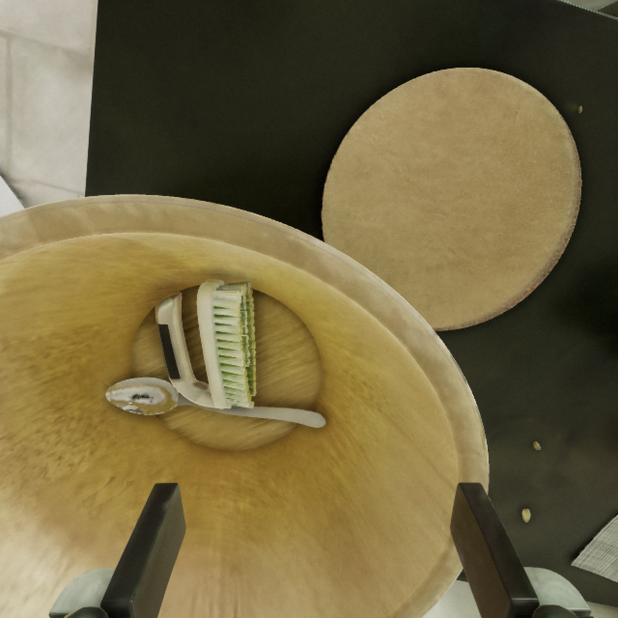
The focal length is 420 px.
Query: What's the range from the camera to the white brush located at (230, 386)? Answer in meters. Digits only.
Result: 0.302
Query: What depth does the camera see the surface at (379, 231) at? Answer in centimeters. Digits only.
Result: 30.3
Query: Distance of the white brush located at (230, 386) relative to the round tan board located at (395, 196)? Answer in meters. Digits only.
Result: 0.179
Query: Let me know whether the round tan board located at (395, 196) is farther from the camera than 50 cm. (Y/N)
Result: N
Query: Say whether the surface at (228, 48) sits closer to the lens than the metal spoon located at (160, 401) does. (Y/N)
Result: Y
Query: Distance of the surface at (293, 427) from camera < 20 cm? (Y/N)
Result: N
